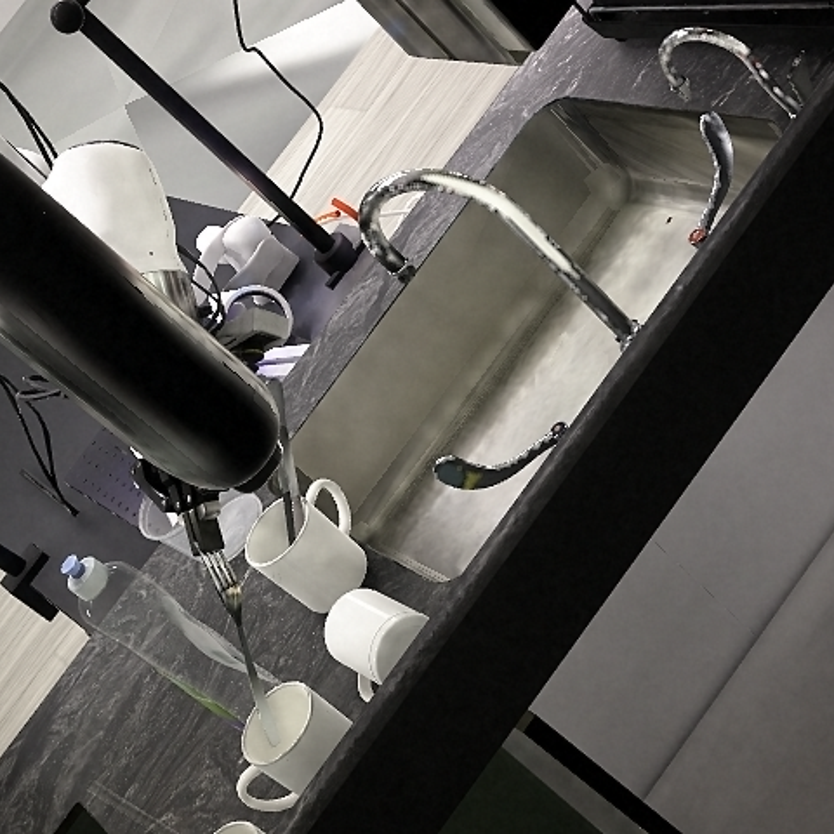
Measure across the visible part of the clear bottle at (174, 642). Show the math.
True size ≈ 5.6 cm
Edge pixels: (156, 670), (193, 617)
Apparent size = √((193 − 156)² + (670 − 617)²) = 65 px
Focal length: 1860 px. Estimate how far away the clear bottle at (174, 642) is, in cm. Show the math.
Depth = focal length × true size ÷ apparent size = 1860 × 5.6 ÷ 65 = 160.2 cm
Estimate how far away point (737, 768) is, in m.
2.267
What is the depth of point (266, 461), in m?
1.341
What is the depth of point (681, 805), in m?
2.295
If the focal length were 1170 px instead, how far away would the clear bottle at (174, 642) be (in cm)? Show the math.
Depth = focal length × true size ÷ apparent size = 1170 × 5.6 ÷ 65 = 100.8 cm
